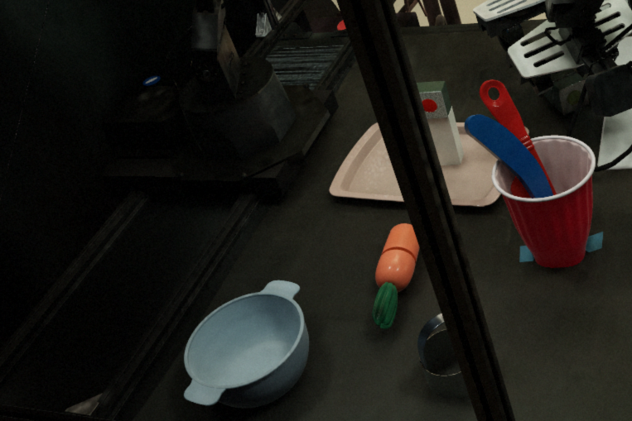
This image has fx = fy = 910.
1. How wide does the light blue bowl at (263, 350) measure?
[1] 1.5 inches [2] 4.8 inches [3] 2.7 inches
2
2. What's the depth to the orange carrot at (402, 266)?
[1] 36.5 inches [2] 64.6 inches [3] 20.6 inches [4] 11.6 inches
1
